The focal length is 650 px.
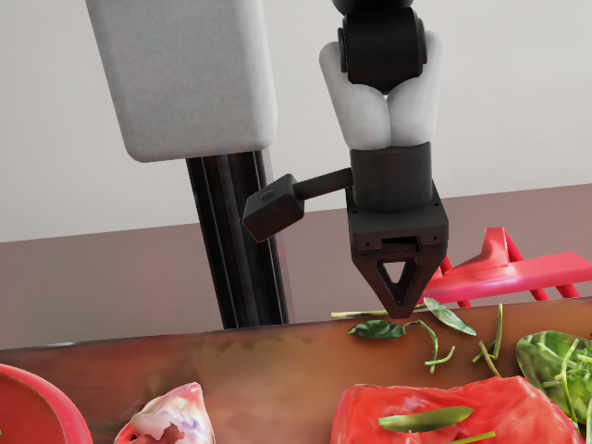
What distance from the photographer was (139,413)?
526mm

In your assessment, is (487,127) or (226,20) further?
(487,127)

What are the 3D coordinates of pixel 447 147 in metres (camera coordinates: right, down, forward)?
(0.512, -0.252, 2.185)

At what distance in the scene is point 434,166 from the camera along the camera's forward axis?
2220 millimetres

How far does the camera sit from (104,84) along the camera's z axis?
209.9cm

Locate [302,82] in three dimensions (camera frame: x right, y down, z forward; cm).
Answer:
(2.2, -44.9, 208.4)

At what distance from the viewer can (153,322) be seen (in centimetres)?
184.8

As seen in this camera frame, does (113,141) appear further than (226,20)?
Yes

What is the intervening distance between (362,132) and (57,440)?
0.279 m

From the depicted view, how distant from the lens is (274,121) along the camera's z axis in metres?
0.700

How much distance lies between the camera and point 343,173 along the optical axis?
0.460 meters

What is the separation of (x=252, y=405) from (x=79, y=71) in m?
1.793

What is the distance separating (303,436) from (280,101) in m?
1.707

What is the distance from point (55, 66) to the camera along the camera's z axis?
207.3 centimetres

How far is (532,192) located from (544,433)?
1941mm

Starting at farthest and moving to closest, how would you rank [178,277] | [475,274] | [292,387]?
[178,277] → [475,274] → [292,387]

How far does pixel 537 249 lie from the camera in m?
1.930
